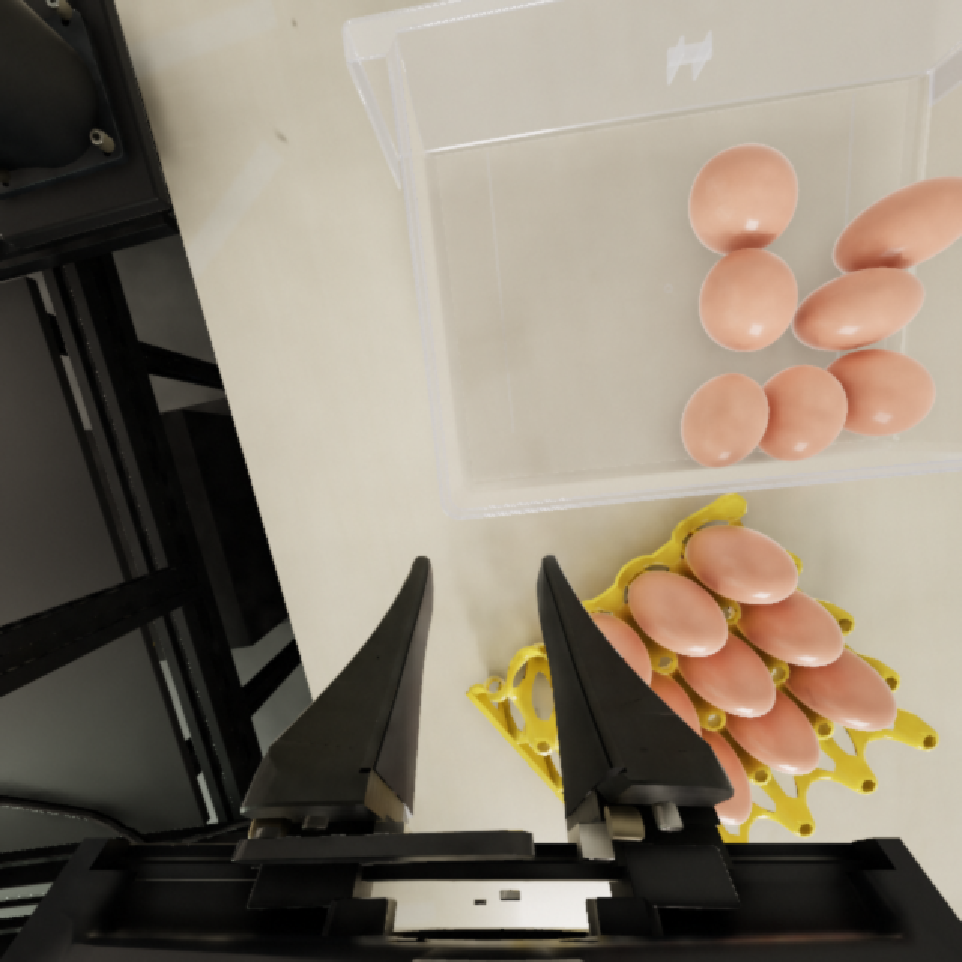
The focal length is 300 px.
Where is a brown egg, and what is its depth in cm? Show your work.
Position in the image: (738, 423)
Edges: (695, 392), (752, 449)
Span in pixels = √((752 − 695)² + (449 − 392)²) = 81 px
Real span ≈ 4.6 cm
Distance = focal length × real span / span in pixels = 300 × 4.6 / 81 = 17.0 cm
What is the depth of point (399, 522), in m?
0.235
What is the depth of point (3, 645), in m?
0.156
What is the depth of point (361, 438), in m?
0.229
